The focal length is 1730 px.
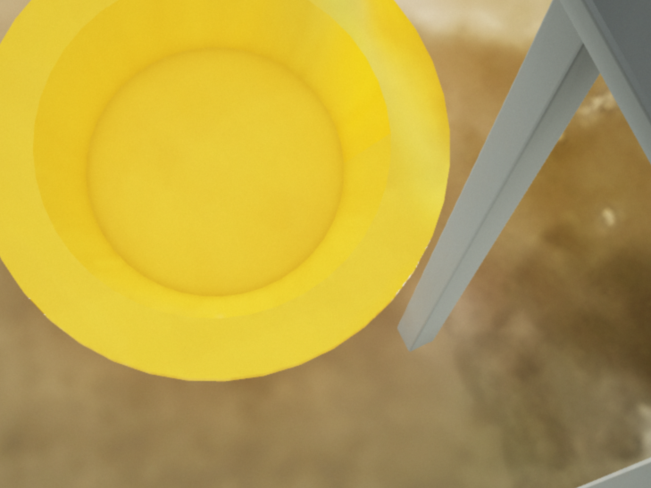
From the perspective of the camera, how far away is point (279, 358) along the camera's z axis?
4.639 feet

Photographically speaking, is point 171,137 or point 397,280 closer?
point 397,280

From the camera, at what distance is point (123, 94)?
61.10 inches

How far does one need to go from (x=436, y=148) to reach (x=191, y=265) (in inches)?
9.53

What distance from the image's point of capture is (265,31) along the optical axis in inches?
60.46

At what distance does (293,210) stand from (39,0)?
286 mm

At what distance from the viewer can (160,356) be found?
55.54 inches

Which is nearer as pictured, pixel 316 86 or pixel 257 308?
pixel 257 308

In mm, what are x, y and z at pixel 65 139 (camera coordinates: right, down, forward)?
(-225, -91, 1500)

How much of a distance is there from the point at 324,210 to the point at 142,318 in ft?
0.694

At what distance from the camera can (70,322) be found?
1414 millimetres

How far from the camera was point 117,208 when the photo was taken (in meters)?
1.530

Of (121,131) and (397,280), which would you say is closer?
(397,280)

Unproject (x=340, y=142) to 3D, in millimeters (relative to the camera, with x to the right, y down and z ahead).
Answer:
(14, -91, 1550)

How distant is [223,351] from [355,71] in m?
0.272

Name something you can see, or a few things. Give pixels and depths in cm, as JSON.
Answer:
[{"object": "yellow bucket", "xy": [158, 123], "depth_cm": 154.7}]

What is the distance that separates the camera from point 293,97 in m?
1.557

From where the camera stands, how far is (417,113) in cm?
146.2
